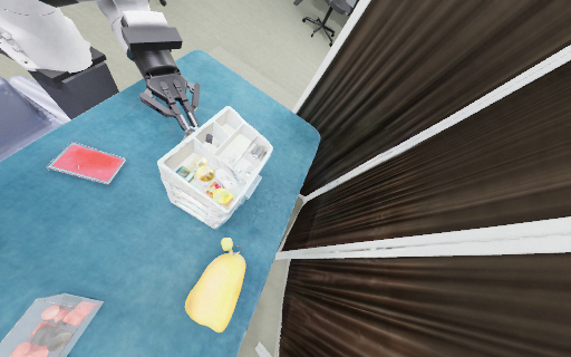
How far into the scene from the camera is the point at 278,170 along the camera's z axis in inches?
28.05

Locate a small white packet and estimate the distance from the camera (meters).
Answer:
[224,177], 0.391 meters

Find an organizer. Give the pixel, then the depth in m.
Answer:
(243, 141), 0.481 m

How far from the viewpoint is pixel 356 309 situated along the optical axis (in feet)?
1.81

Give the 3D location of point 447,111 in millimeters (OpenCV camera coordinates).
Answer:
(586, -244, 648)

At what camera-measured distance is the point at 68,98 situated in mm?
603

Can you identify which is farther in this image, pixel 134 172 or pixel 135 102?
pixel 135 102

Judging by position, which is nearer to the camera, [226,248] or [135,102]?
[226,248]

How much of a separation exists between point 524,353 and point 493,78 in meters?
0.68

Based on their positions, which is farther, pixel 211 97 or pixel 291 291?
pixel 291 291

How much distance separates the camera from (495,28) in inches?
18.50

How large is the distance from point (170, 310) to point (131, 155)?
43.2 cm

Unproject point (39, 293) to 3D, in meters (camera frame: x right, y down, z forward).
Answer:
(-0.495, 0.232, 0.361)

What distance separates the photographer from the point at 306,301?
2.575 feet

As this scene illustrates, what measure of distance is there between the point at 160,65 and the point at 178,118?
105 mm

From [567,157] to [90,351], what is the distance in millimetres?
976

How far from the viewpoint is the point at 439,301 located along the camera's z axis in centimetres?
38.4

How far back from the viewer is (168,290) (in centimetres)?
44.0

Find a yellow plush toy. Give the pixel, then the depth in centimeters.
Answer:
(219,309), 38.8 centimeters

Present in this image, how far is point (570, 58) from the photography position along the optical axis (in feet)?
1.46
